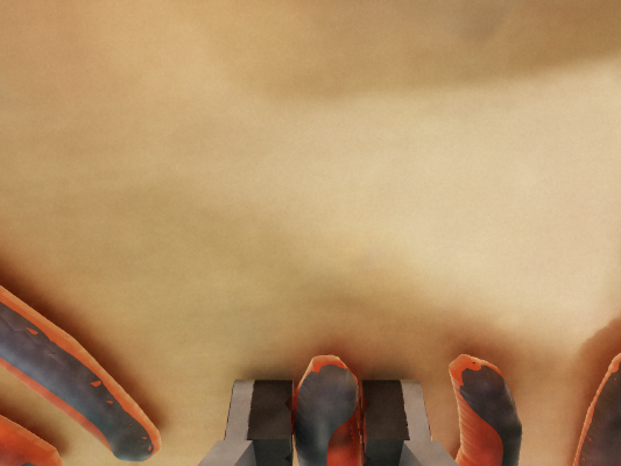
### is point (590, 422) closer than 5.8 centimetres to the camera
(Y/N)
N.

### Point (276, 400) is how far from point (485, 396)? I need it in cm.
4.7

### So how far is point (54, 364) from point (368, 431)? I need it in cm.
6.9

### What depth would a depth sensor at the camera report for point (54, 364)? I need it in cm.
10.0

